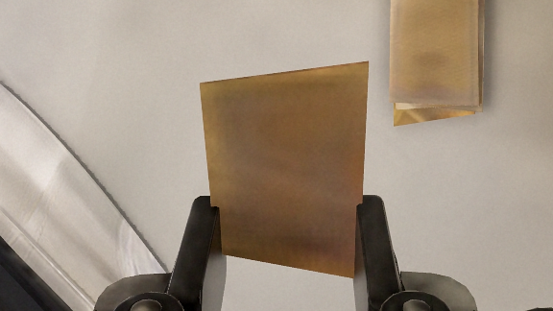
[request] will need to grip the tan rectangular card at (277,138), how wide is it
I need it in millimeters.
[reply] about 32 mm
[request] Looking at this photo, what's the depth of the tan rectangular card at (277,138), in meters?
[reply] about 0.137 m
